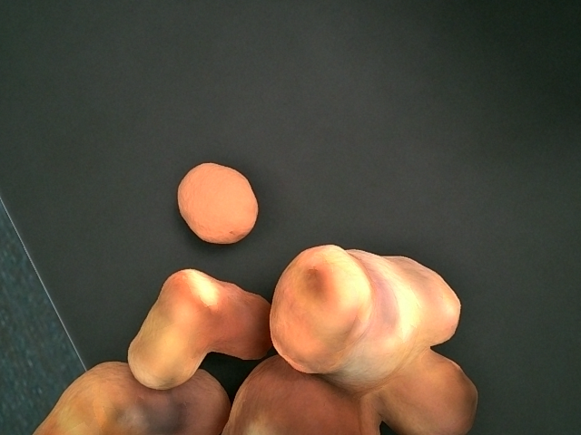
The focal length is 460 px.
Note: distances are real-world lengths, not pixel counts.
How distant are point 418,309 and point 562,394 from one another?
0.06 meters

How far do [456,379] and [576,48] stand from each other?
105 mm

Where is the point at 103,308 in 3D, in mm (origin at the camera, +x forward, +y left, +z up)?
(175, 71, -34)

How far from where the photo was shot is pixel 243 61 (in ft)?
0.54

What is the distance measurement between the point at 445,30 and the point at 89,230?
0.14 meters

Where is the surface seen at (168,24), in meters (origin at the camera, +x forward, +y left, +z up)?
(0.170, 0.045, 0.071)

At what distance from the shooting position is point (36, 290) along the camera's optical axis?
2.750 feet

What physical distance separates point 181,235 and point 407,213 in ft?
0.26

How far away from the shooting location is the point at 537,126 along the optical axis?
0.14 metres

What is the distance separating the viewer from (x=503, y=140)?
144 millimetres

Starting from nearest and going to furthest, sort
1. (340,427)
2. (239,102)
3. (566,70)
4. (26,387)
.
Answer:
(340,427) < (566,70) < (239,102) < (26,387)

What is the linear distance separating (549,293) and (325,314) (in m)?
0.08

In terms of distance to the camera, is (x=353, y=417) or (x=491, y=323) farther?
(x=491, y=323)

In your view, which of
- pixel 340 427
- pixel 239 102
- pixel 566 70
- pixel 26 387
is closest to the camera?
pixel 340 427

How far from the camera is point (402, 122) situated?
0.15m

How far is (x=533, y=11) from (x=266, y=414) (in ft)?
0.47

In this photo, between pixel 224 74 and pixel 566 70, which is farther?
pixel 224 74

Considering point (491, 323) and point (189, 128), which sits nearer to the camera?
point (491, 323)

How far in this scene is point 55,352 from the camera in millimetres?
829

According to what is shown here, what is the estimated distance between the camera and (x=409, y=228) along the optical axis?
0.494 feet

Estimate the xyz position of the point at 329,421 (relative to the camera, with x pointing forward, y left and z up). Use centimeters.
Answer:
(11.8, -1.0, -5.2)

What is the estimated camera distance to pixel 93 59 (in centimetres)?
17.7

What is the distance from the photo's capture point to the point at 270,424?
0.12 m
